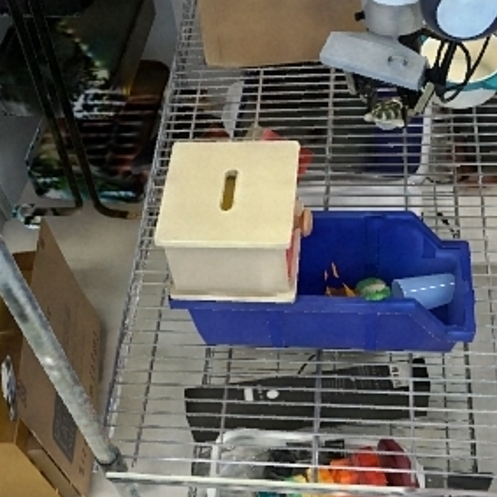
Question: Judging by the image, how wide do you think the wooden box at (215, 230) is?
A. 0.123 m
B. 0.175 m
Answer: B

Question: Quick one: depth of the blue plastic bin at (290, 324)?
A. 2.069 m
B. 1.043 m
Answer: B

Question: Quick one: depth of the wooden box at (215, 230)?
A. 0.476 m
B. 0.917 m
Answer: B

